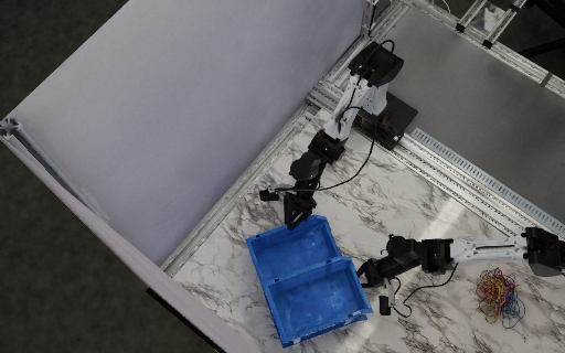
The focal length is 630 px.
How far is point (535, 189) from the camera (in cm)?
183.7
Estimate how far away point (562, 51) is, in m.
2.896
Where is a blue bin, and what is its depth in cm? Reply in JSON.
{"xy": [307, 307], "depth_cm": 160.1}
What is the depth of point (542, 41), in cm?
291.9
